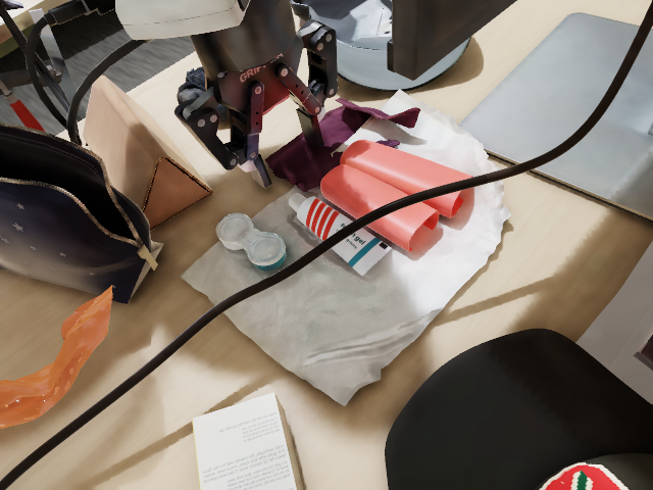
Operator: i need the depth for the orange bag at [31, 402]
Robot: Roughly 26.7 cm.
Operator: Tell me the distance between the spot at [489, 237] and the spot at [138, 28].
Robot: Roughly 27.3 cm.
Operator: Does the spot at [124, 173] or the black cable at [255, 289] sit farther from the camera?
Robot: The spot at [124, 173].
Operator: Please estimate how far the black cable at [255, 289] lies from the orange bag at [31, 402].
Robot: Roughly 14.0 cm.
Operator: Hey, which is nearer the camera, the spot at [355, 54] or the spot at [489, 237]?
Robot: The spot at [489, 237].
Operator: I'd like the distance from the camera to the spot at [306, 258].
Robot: Roughly 29.3 cm.
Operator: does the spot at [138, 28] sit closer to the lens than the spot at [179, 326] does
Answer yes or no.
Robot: Yes.
